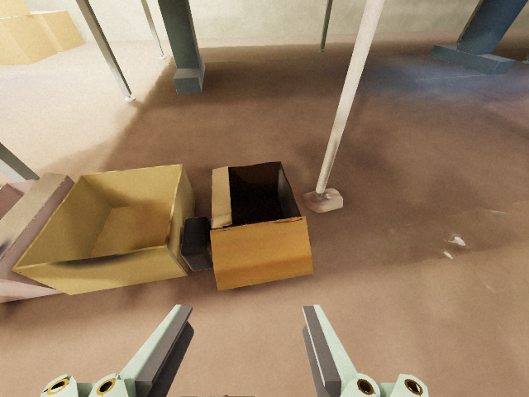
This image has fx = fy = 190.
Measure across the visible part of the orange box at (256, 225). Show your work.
Physical size ≈ 39.3 cm
Edge pixels: (247, 165), (265, 281)
Apparent size = √((265 − 247)² + (281 − 165)²) = 117 px
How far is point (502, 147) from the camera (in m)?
1.082
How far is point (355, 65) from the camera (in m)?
0.452
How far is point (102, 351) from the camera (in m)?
0.475
